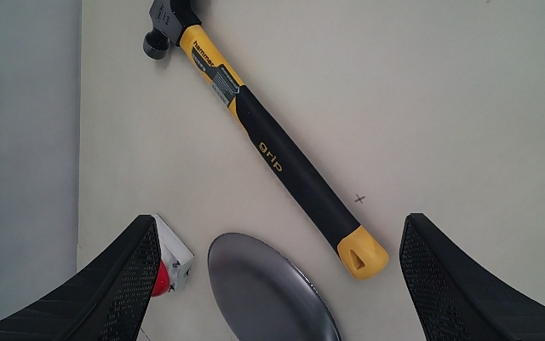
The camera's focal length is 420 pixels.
<question>I want to know how far the silver metal plate seen at [266, 293] is from the camera. Tell me briefly.</question>
<answer>About 42.6 cm from the camera.</answer>
<question>Would the surface at [146, 90] be more than 21 cm from the camera in this shot?</question>
<answer>Yes</answer>
<question>I want to know how far the surface at [87, 215] is from the camera. Tell me briefly.</question>
<answer>Roughly 78.5 cm.</answer>
<question>Looking at this photo, would you say the surface at [463, 288] is nearer to the camera than the surface at [215, 141]?</question>
<answer>Yes</answer>
